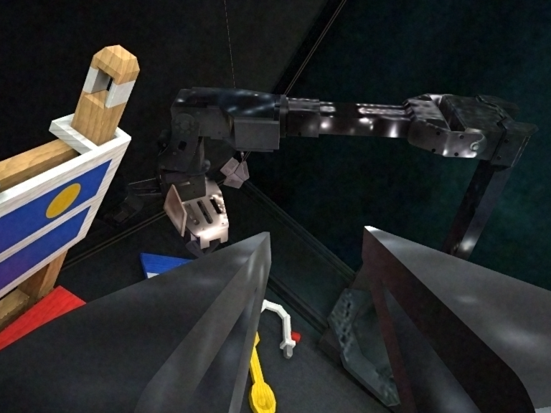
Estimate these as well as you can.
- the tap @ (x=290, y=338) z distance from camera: 24.8 inches
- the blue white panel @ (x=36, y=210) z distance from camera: 9.4 inches
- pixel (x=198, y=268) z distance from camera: 3.1 inches
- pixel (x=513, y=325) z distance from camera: 2.0 inches
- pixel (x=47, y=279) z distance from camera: 13.6 inches
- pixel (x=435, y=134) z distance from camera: 16.3 inches
